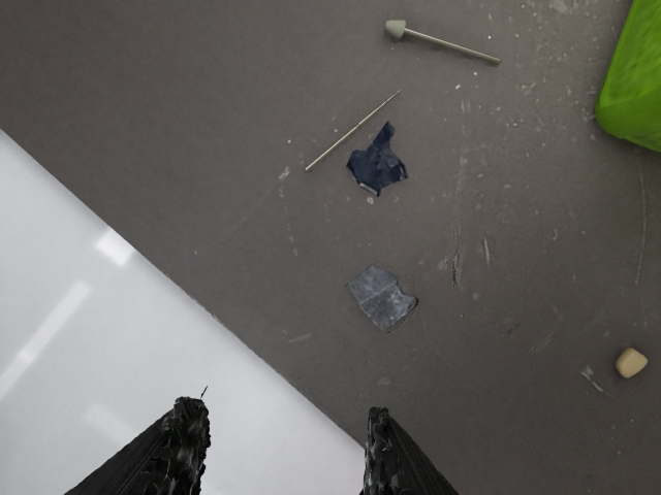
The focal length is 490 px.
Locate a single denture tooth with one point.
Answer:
[629, 360]

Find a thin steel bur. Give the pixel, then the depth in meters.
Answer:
(326, 153), 0.179 meters

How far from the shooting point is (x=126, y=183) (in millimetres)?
179

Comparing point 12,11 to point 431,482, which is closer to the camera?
point 431,482

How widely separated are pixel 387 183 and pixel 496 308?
0.217 ft

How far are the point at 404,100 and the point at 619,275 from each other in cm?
11.0

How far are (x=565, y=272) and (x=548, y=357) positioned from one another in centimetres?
3.5

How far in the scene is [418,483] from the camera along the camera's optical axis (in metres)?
0.067

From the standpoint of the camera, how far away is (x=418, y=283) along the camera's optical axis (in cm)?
19.0

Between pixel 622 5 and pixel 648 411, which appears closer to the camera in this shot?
pixel 622 5

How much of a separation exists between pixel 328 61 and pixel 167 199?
7.8cm

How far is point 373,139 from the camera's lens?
0.182m

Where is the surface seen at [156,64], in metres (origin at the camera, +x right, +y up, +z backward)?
(-0.062, 0.065, -0.174)

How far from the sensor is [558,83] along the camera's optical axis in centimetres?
18.3

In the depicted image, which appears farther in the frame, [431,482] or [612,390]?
[612,390]

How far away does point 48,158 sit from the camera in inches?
6.94

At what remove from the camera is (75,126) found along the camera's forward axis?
17.5 cm

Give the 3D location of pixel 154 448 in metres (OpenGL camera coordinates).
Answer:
(-0.025, -0.029, -0.071)

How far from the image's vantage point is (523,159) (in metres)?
0.186
